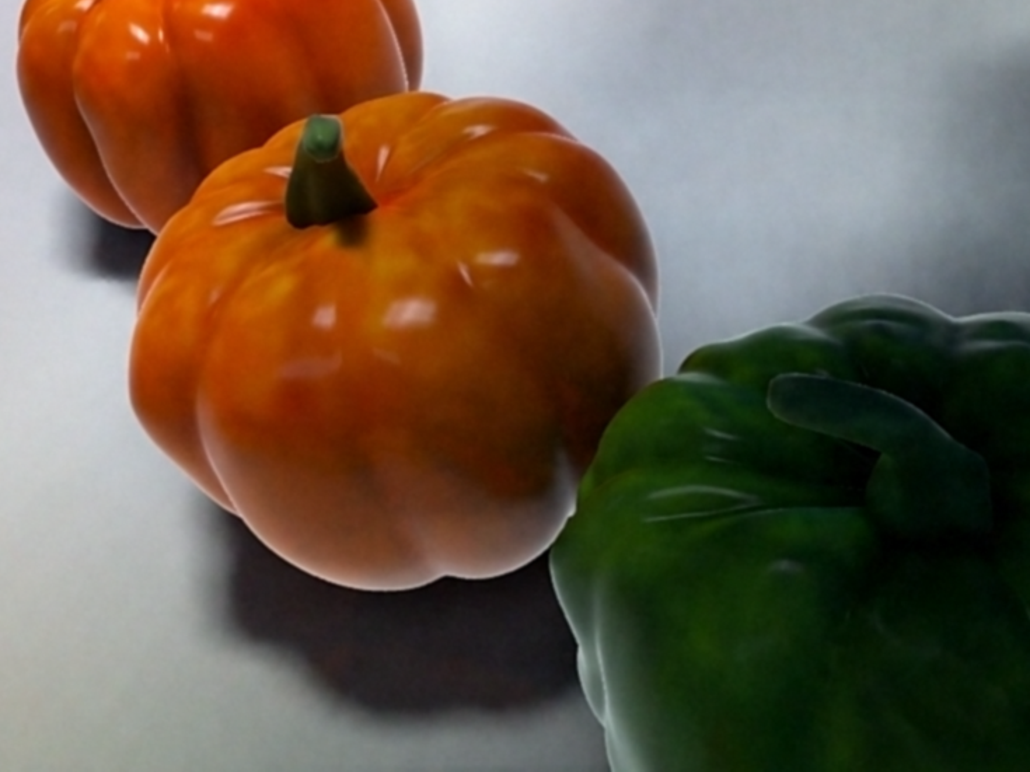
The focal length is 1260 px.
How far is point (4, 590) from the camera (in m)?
0.224
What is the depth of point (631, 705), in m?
0.136
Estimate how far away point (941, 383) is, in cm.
14.7
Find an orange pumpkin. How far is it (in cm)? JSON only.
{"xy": [307, 363], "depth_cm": 16.4}
